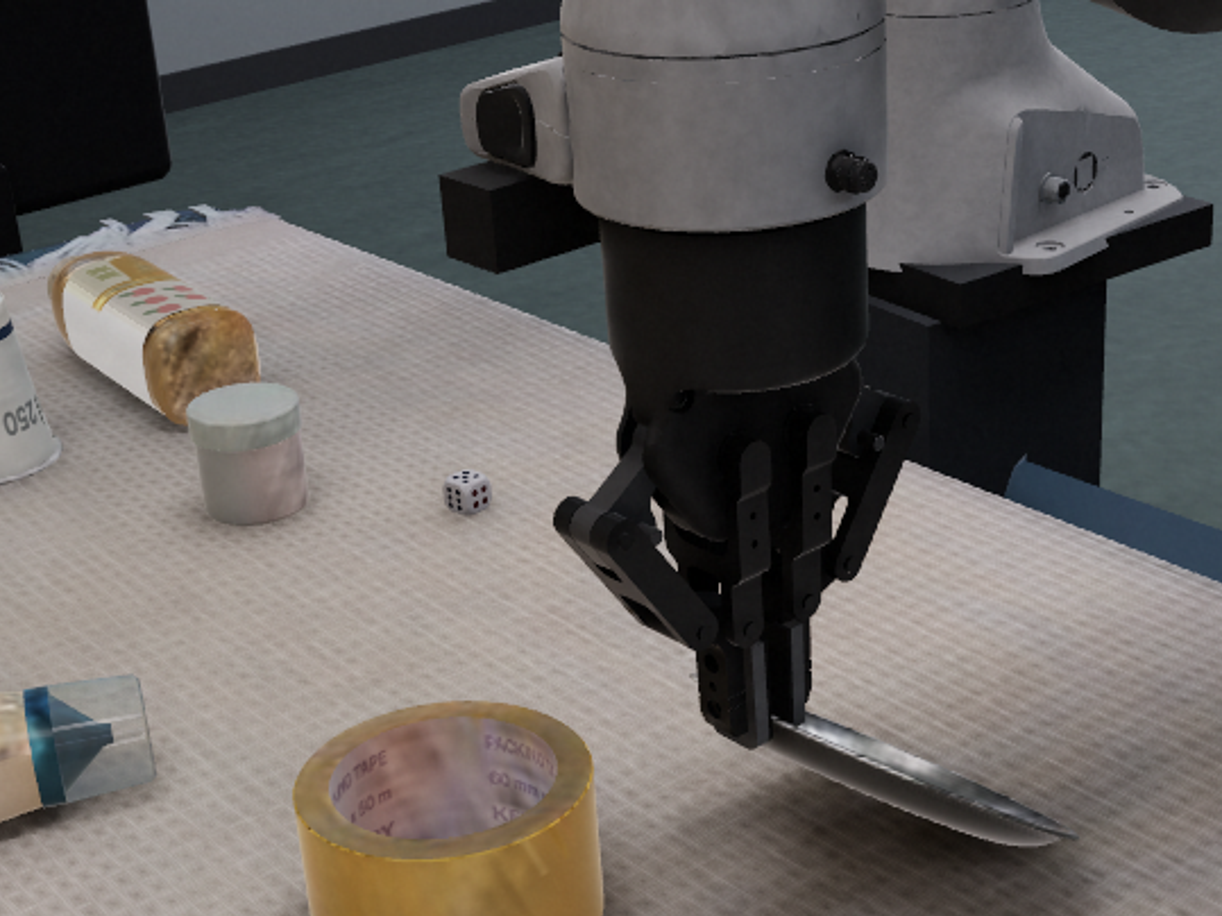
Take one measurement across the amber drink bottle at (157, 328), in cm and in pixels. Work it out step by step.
True span ≈ 6.2 cm
Opposite edges: (120, 383), (188, 285)
Apparent span = √((188 - 120)² + (383 - 285)²) = 119 px
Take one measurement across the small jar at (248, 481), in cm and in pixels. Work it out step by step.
True span ≈ 4.8 cm
Opposite edges: (201, 489), (305, 473)
Apparent span = √((305 - 201)² + (489 - 473)²) = 105 px
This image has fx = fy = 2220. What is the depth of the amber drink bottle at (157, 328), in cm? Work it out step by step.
Distance from the camera = focal length × true span / apparent span = 2220 × 6.2 / 119 = 115.7 cm
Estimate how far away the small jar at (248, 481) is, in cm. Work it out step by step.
Distance from the camera = focal length × true span / apparent span = 2220 × 4.8 / 105 = 101.5 cm
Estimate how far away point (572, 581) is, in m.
0.96
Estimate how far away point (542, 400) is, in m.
1.15
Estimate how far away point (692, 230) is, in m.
0.58
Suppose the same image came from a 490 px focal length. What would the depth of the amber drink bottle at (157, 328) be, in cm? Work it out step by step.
Distance from the camera = focal length × true span / apparent span = 490 × 6.2 / 119 = 25.5 cm
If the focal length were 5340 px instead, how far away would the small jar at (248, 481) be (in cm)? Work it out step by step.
Distance from the camera = focal length × true span / apparent span = 5340 × 4.8 / 105 = 244.1 cm
